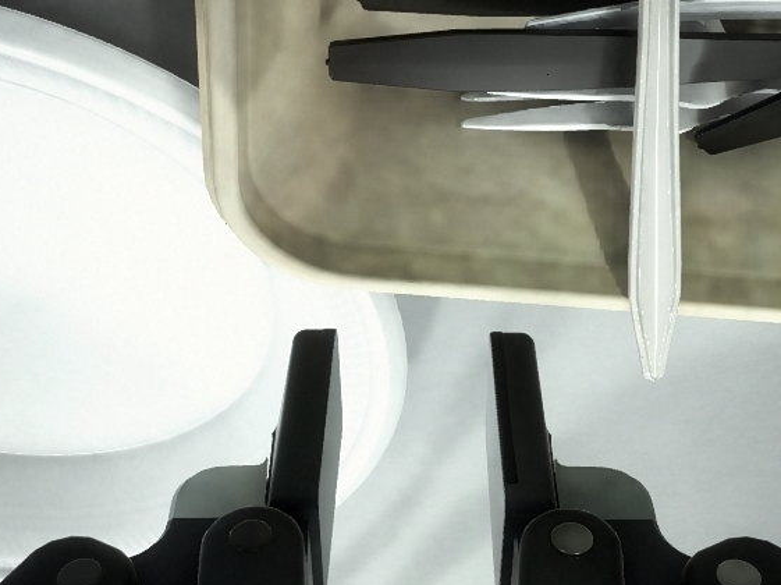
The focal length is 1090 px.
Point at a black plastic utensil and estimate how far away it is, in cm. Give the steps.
Pixel: (565, 68)
Edge pixels: (481, 29), (481, 91)
Span in pixels = 91 - 29 = 62 px
True span ≈ 1.2 cm
Distance = focal length * true span / span in pixels = 1090 * 1.2 / 62 = 21.1 cm
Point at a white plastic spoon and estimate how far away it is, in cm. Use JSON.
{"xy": [648, 220], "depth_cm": 21.0}
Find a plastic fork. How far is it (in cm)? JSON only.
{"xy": [588, 117], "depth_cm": 21.8}
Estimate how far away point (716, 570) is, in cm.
12.3
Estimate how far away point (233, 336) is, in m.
0.305
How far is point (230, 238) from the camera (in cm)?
27.5
